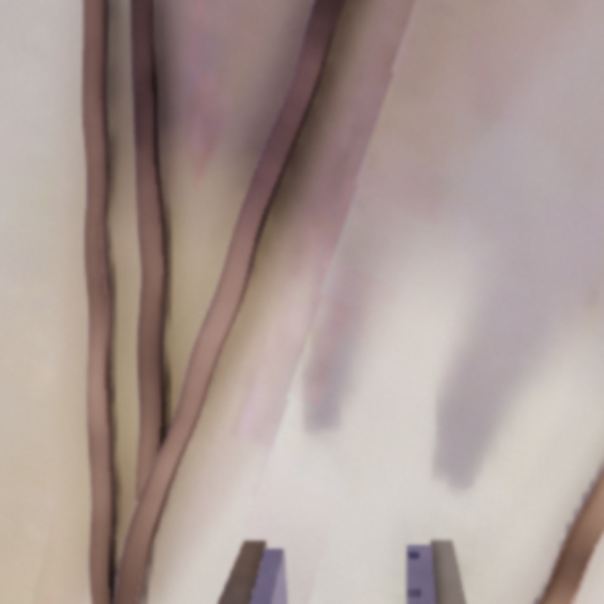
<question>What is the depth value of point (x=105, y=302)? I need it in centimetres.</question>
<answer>I'd say 18.2cm.</answer>
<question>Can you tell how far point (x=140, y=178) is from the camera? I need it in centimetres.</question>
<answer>Estimated at 18.1cm.</answer>
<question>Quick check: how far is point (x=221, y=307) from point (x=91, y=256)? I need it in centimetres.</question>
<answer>3.4cm</answer>
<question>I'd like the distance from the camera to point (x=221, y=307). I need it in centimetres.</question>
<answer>16.8cm or so.</answer>
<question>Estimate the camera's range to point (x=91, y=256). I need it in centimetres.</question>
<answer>I'd say 18.4cm.</answer>
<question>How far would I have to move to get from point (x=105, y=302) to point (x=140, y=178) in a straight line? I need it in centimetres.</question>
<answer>2.7cm or so.</answer>
